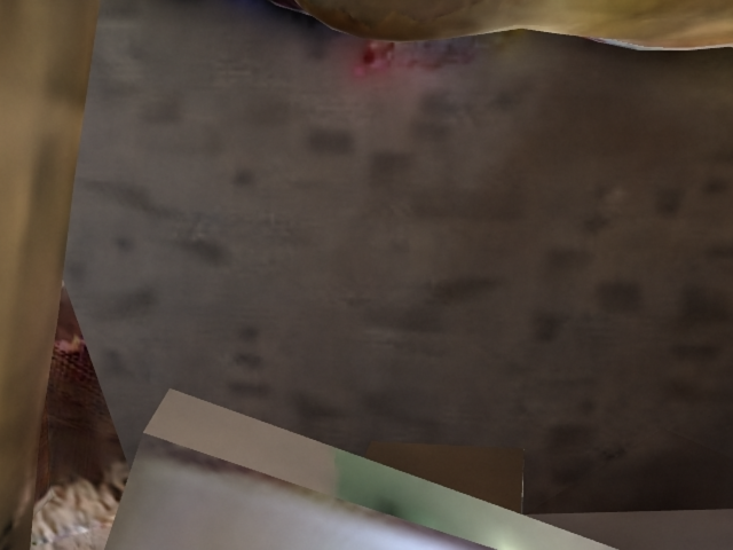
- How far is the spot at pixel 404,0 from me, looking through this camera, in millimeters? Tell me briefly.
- It's 197 mm away.
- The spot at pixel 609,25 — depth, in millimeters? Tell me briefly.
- Close to 196 mm.
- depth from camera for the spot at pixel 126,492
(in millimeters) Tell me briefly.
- Roughly 143 mm from the viewpoint.
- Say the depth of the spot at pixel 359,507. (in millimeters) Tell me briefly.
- The spot at pixel 359,507 sits about 139 mm away.
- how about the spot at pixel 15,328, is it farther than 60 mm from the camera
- Yes
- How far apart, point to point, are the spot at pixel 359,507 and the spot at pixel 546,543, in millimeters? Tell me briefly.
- About 30 mm, straight-line.
